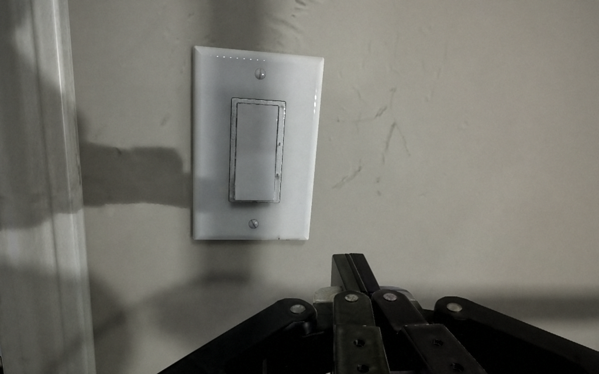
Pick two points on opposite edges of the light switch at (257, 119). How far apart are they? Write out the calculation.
Actual span ~ 12.1 cm
Opposite edges: (257, 239), (258, 51)
Apparent span = sqrt((258 - 257)**2 + (239 - 51)**2) = 188 px
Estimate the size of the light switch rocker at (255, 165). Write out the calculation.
Actual span ~ 6.1 cm
Opposite edges: (254, 200), (257, 104)
Apparent span = sqrt((257 - 254)**2 + (200 - 104)**2) = 96 px
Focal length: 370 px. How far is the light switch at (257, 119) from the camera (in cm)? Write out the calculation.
Distance from the camera = focal length * actual span / apparent span = 370 * 12.1 / 188 = 23.8 cm
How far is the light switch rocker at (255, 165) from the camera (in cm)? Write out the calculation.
Distance from the camera = focal length * actual span / apparent span = 370 * 6.1 / 96 = 23.5 cm
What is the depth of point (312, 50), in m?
0.23
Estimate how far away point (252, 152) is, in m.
0.24
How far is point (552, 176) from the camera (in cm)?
29.2
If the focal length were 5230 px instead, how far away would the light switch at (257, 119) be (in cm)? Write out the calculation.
Distance from the camera = focal length * actual span / apparent span = 5230 * 12.1 / 188 = 336.6 cm
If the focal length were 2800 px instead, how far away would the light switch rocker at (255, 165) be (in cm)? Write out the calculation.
Distance from the camera = focal length * actual span / apparent span = 2800 * 6.1 / 96 = 177.9 cm
